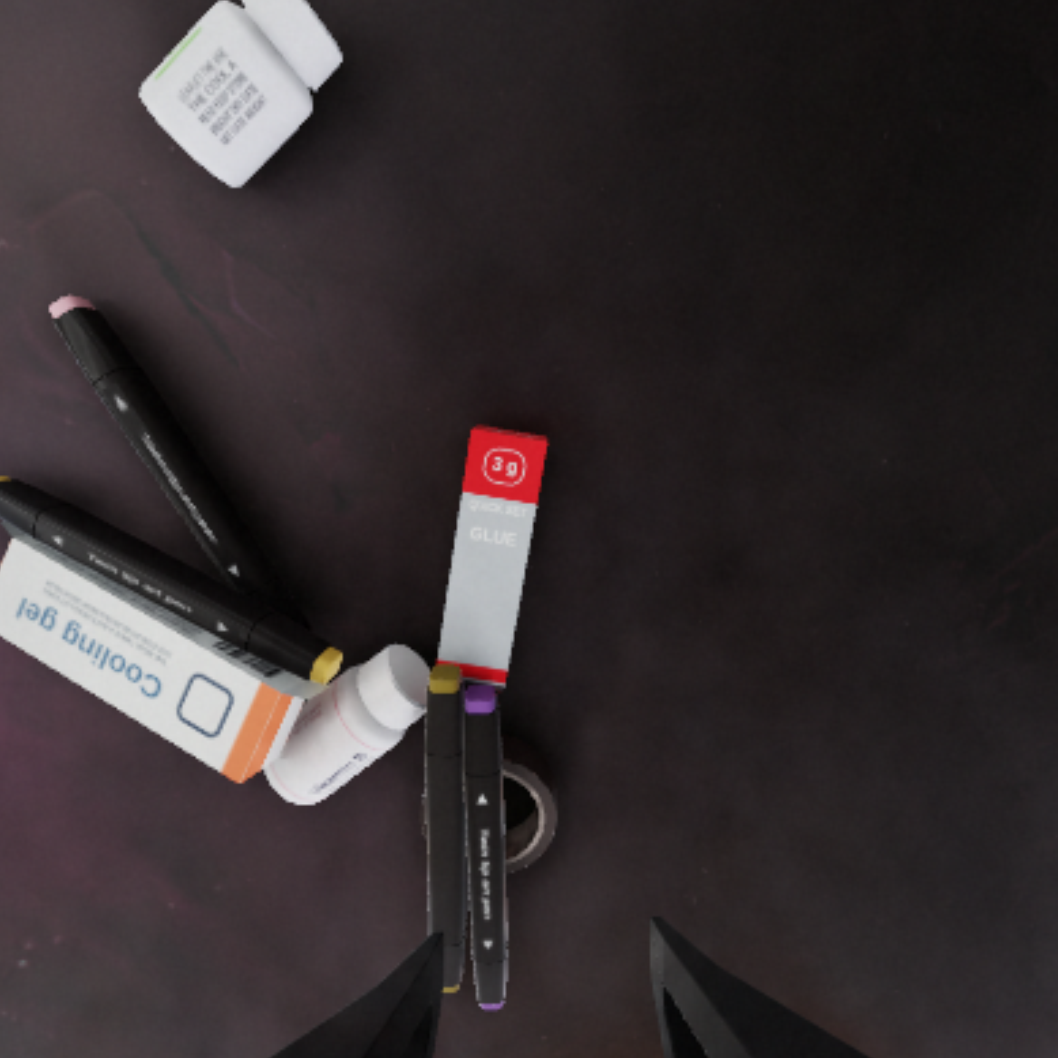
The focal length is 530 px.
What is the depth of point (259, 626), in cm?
18.6
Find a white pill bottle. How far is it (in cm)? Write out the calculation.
Location: (216, 88)
Edge pixels: (180, 146), (310, 8)
Span in pixels = √((310 - 180)² + (146 - 8)²) = 190 px
Actual span ≈ 5.6 cm
Depth = focal length · actual span / span in pixels = 530 · 5.6 / 190 = 15.6 cm
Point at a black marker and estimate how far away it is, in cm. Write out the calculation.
Location: (118, 395)
Edge pixels: (63, 296), (235, 554)
Span in pixels = √((235 - 63)² + (554 - 296)²) = 310 px
Actual span ≈ 10.6 cm
Depth = focal length · actual span / span in pixels = 530 · 10.6 / 310 = 18.1 cm
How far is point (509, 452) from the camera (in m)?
0.182
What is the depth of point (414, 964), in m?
0.116
